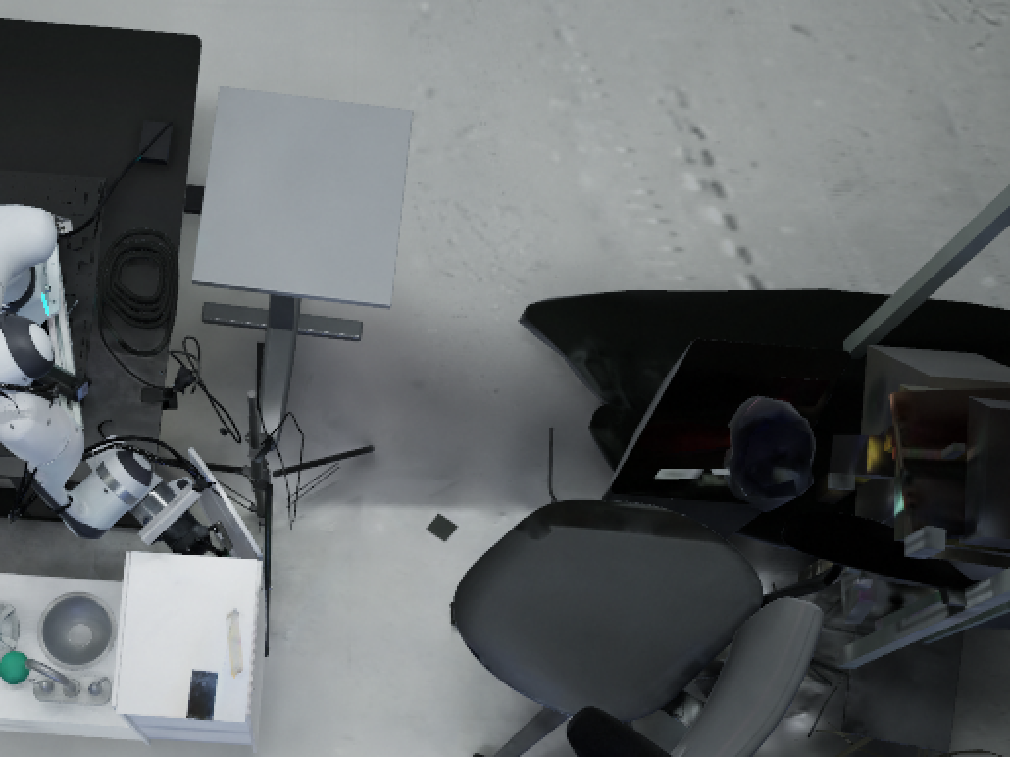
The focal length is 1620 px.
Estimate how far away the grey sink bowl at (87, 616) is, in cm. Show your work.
Actual size ≈ 16.4 cm
Edges: (76, 592), (76, 670)
Size in pixels = 670 - 592 = 78 px
Distance = focal length * actual size / size in pixels = 1620 * 16.4 / 78 = 340.6 cm
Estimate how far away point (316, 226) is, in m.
3.421
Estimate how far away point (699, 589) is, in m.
3.427
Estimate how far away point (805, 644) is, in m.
2.768
